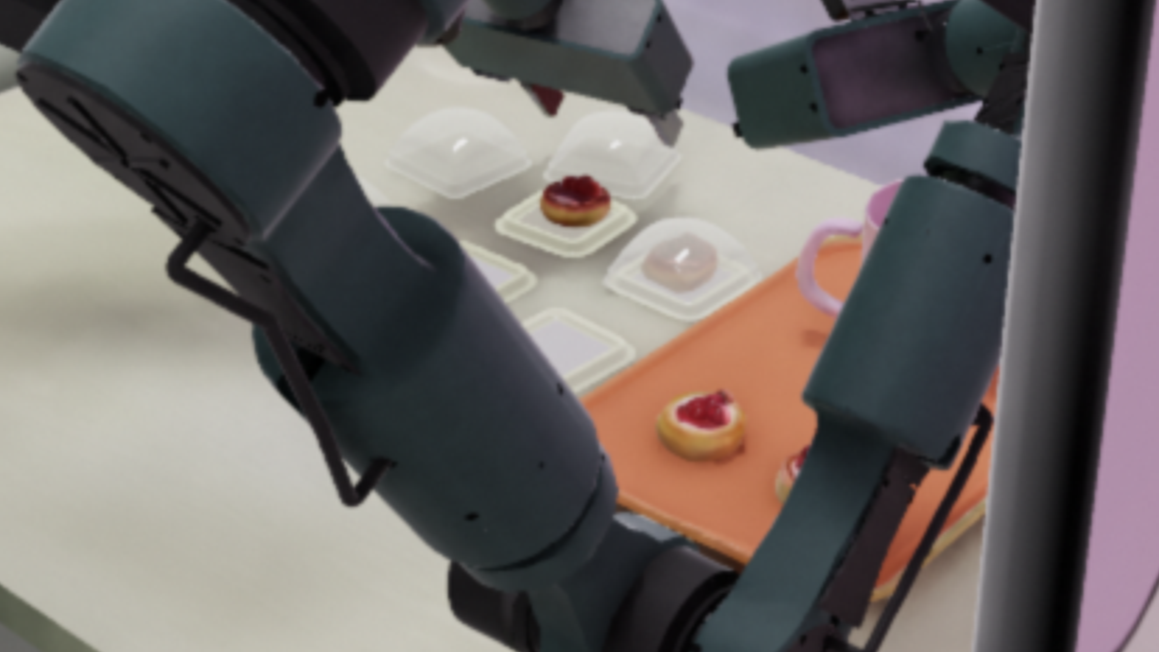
Not the pixel distance, the real one: how far is the clear lid at pixel x=480, y=146 from the egg tart at pixel x=594, y=200? Answer in metres. Just the number.
0.09
Estimate depth: the egg tart at pixel x=594, y=200. Answer in metres. Just the number.
1.38
Set the gripper width for the clear lid at pixel x=480, y=146: how wide is it? Answer in metres. Just the number.
0.07
